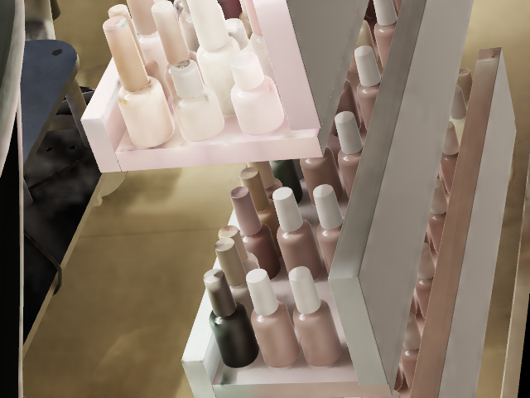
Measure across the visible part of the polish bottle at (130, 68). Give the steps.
Actual size ≈ 8.2 cm
Edges: (113, 17), (157, 145)
Size in the image = √((157 − 113)² + (145 − 17)²) = 135 px
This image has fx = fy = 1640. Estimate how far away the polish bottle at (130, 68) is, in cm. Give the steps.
Distance = focal length × actual size / size in the image = 1640 × 8.2 / 135 = 99.6 cm
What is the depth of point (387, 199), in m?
1.082
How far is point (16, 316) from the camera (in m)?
0.825
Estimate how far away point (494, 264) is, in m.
1.443
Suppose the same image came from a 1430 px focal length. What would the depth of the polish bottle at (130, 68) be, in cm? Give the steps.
Distance = focal length × actual size / size in the image = 1430 × 8.2 / 135 = 86.9 cm
